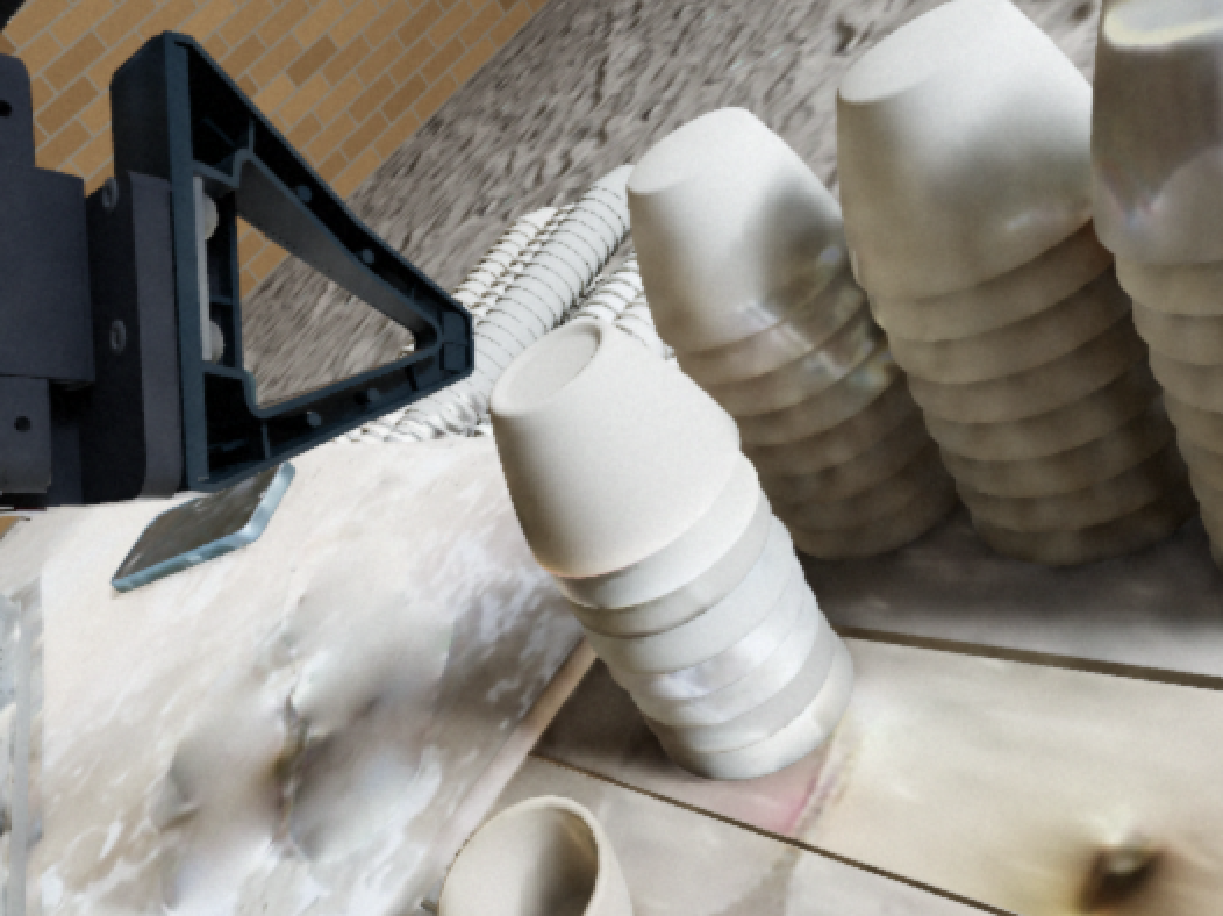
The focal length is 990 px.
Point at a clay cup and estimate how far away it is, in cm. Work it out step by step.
Location: (547, 910)
Edges: (440, 898), (630, 898)
Size in the image = 630 - 440 = 190 px
True size ≈ 5.9 cm
Distance = focal length × true size / size in the image = 990 × 5.9 / 190 = 30.7 cm
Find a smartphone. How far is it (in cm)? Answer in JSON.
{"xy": [233, 521], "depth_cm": 68.6}
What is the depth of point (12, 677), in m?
0.703
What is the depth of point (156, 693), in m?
0.601
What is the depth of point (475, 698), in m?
0.413
